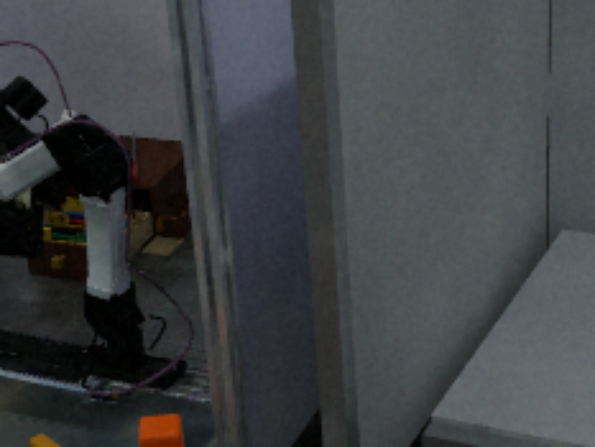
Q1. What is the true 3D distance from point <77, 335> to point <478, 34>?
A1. 0.91 m

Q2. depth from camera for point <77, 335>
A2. 2.87 m

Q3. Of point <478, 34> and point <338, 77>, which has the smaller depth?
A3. point <338, 77>

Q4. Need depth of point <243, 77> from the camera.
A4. 2.26 m

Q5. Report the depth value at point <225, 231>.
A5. 2.19 m

